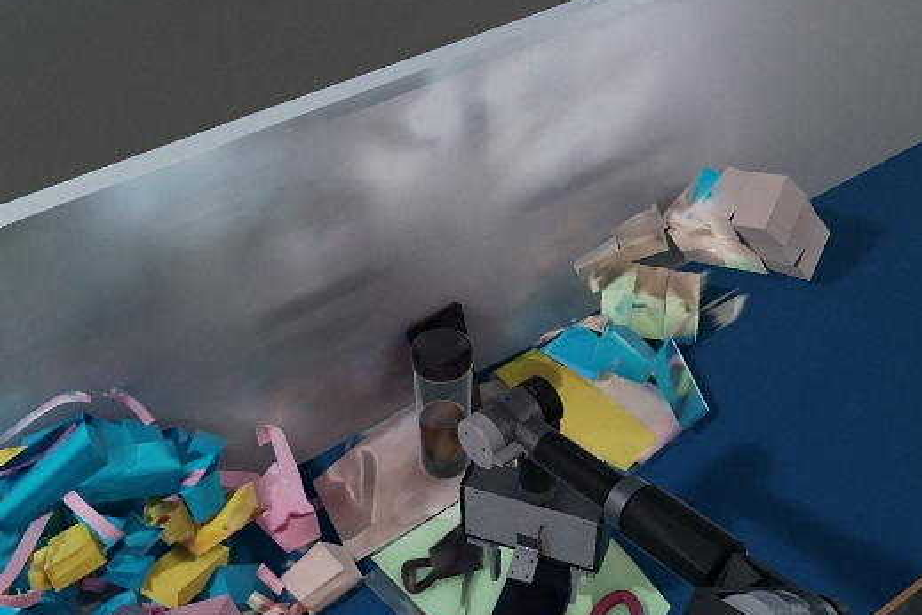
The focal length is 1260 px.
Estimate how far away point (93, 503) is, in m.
1.294
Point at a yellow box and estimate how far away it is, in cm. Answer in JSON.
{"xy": [183, 571], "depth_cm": 132.1}
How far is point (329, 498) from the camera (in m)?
1.528
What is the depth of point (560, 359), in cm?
168.7
